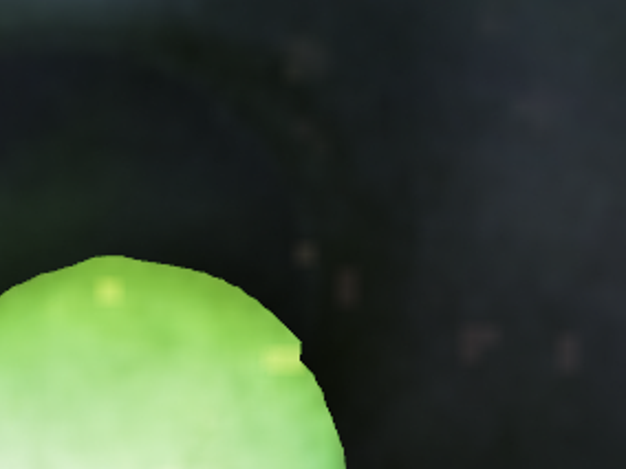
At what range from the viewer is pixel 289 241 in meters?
0.215

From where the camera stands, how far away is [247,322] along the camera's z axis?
17.3 centimetres

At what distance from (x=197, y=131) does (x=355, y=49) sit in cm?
2.7

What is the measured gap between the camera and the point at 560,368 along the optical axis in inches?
7.62

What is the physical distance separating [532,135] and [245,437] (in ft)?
0.193

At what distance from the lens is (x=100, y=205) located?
210 mm

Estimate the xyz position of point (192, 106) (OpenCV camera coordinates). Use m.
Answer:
(-0.018, -0.019, 0.211)

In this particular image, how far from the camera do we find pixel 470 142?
0.199 meters

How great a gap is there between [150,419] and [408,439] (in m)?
0.063

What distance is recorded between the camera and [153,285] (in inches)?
6.78

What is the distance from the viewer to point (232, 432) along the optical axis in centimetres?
16.2

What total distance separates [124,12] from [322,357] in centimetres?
6.0

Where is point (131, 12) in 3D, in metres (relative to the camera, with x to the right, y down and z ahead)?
(-0.027, -0.033, 0.206)

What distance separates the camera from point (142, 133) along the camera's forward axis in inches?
8.28

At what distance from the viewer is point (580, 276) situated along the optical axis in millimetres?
190

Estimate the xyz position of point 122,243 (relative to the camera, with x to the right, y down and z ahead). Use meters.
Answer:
(-0.029, 0.001, 0.211)
